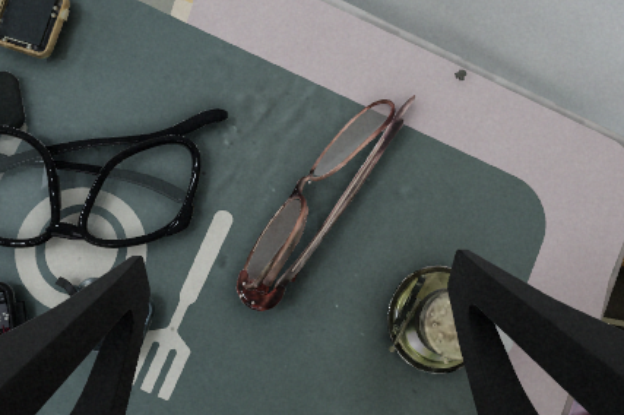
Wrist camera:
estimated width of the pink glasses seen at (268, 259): 3.2cm
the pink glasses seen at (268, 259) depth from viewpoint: 25.8cm
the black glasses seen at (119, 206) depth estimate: 26.7cm
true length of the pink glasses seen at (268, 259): 14.9cm
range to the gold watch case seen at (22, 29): 27.0cm
